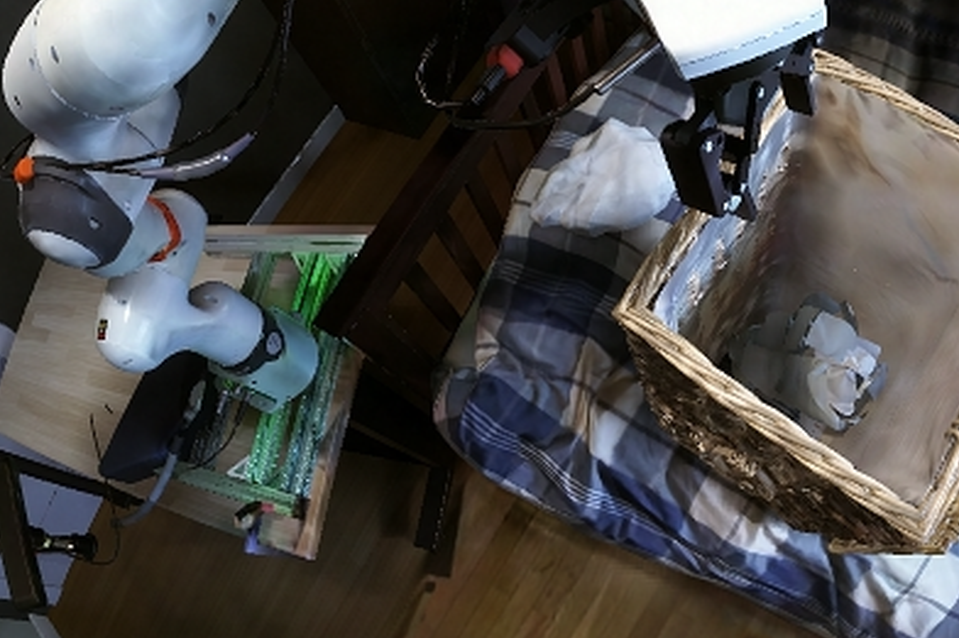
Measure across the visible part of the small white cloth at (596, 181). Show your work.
True span ≈ 17.2 cm
Edge pixels: (570, 155), (639, 224)
Span in the image = √((639 − 570)² + (224 − 155)²) = 98 px
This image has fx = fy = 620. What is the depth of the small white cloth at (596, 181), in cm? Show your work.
Distance from the camera = focal length × true span ÷ span in the image = 620 × 17.2 ÷ 98 = 108.8 cm
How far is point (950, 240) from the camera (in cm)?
55.8
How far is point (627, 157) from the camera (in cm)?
101.6
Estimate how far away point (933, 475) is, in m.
0.395
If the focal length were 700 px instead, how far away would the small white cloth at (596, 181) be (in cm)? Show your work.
Distance from the camera = focal length × true span ÷ span in the image = 700 × 17.2 ÷ 98 = 122.9 cm
